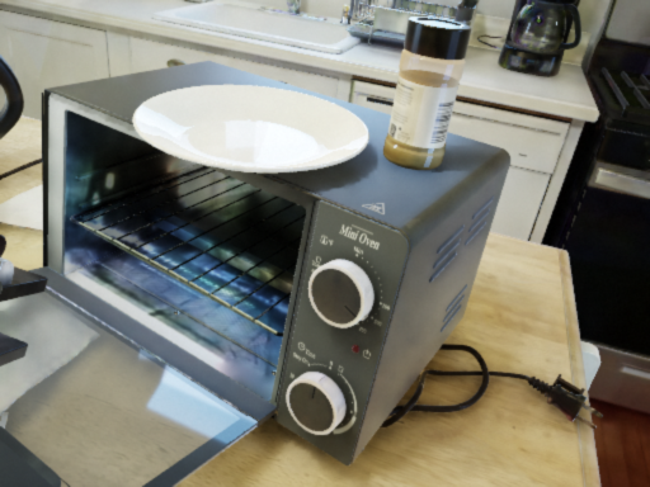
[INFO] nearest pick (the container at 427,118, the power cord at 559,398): container
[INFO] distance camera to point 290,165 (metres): 0.392
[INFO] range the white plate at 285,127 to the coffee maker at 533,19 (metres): 1.512
